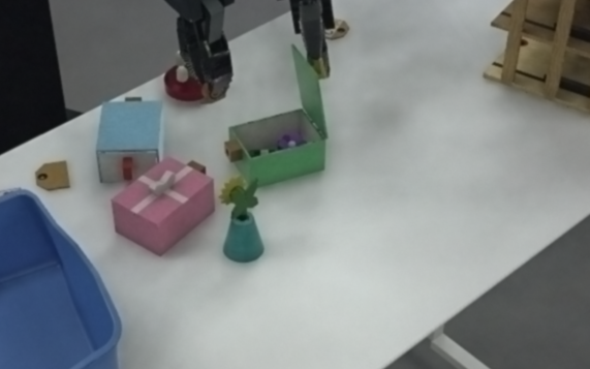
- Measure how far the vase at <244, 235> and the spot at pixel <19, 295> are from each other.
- 0.9 ft
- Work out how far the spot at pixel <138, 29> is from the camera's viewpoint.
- 10.3 ft
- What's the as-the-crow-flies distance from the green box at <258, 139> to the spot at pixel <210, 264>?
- 0.7 ft
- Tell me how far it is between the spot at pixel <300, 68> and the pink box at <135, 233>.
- 1.0 ft
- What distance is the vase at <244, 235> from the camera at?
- 4.2 ft
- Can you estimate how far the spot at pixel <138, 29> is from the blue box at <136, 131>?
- 5.9 ft
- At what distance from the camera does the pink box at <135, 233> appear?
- 4.3 ft
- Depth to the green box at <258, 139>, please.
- 4.8 ft
